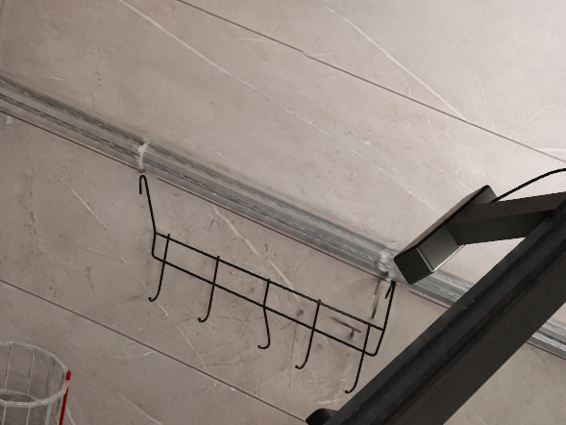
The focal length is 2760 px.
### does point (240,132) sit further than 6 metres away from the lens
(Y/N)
N

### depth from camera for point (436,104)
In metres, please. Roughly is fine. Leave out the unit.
3.4

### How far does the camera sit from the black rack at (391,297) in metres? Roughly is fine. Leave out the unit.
3.5

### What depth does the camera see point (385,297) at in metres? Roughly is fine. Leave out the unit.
3.5

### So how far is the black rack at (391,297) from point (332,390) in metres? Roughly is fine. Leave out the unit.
0.2

